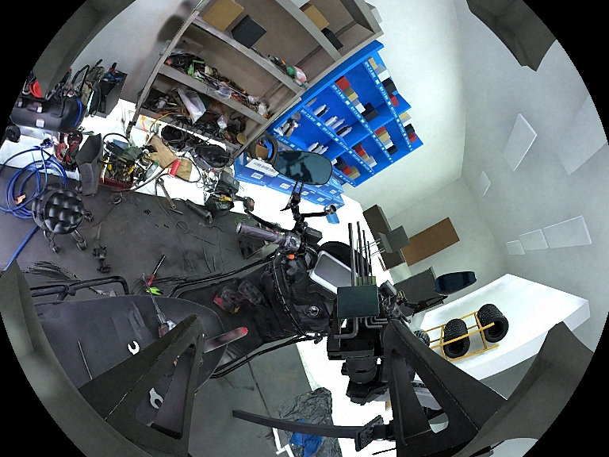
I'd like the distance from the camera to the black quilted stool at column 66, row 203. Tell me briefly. It's 24.7 inches away.
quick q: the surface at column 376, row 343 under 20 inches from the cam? Yes
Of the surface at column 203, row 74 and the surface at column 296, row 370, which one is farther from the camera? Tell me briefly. It would be the surface at column 296, row 370.
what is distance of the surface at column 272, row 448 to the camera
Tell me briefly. I'd say 37.5 inches.
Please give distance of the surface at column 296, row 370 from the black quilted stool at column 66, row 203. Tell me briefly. Estimated: 77.4 inches.
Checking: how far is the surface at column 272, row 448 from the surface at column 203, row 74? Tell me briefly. Somewhere around 109.5 inches.
